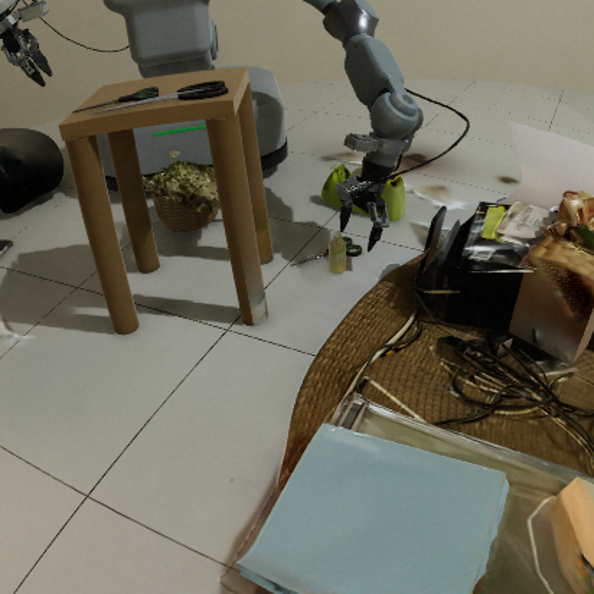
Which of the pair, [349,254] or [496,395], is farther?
[349,254]

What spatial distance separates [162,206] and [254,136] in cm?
37.0

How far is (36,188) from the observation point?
166.3 centimetres

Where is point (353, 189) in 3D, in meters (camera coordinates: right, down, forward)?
(0.113, -0.222, 1.118)

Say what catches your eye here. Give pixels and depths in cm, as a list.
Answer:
- black plastic bag [19,166]: 160.2 cm
- open black box [489,255]: 96.6 cm
- woven basket [186,186]: 128.9 cm

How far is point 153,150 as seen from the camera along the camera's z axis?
1.498 meters

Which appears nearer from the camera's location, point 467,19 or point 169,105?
point 169,105

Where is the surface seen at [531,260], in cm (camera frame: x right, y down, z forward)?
(41.3, -7.8, 92.7)

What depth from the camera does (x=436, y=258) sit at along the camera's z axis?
1.012 meters

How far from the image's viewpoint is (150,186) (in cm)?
132.9

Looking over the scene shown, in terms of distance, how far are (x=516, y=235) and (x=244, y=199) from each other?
20.02 inches

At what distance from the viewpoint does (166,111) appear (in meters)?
0.846

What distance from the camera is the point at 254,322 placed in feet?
3.561

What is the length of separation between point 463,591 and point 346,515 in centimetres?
18.6

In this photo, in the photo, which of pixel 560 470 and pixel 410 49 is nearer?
pixel 560 470

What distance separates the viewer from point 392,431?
0.816 metres

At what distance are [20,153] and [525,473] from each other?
5.672 ft

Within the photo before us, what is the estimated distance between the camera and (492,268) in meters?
0.974
